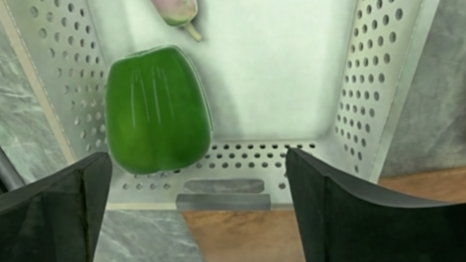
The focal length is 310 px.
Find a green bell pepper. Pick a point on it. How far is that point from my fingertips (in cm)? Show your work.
Where the fingertips would meet: pixel (196, 143), depth ≈ 14.6 cm
Green bell pepper: pixel (159, 97), depth ≈ 19.5 cm
Ahead = object depth − fingertip depth = 19.5 − 14.6 = 4.9 cm
Right of the fingertips ≈ -2.7 cm
Down from the fingertips ≈ -3.4 cm
Straight-line distance = √(ahead² + right² + down²) = √(4.9² + (-2.7)² + (-3.4)²) = 6.5 cm
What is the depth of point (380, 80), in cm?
18.2
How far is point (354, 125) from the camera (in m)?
0.22
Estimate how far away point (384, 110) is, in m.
0.18
